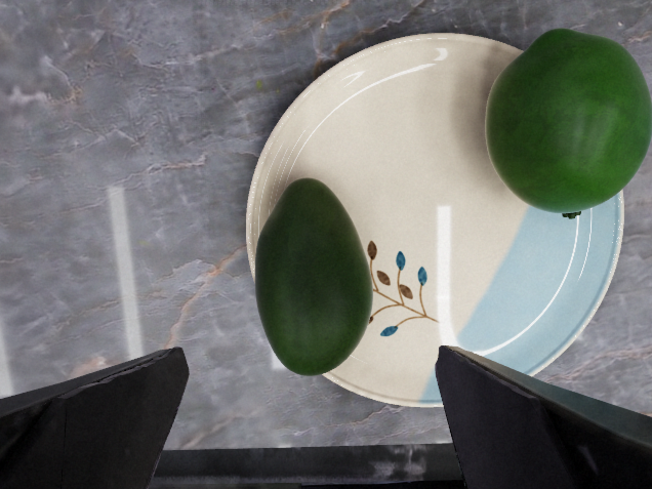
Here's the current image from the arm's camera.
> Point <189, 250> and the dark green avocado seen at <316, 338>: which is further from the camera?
point <189, 250>
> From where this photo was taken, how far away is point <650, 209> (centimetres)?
about 22.1 centimeters
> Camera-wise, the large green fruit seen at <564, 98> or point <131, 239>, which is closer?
the large green fruit seen at <564, 98>
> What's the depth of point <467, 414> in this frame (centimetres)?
about 8.7 centimeters
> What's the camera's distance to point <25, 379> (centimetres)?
about 24.1 centimeters
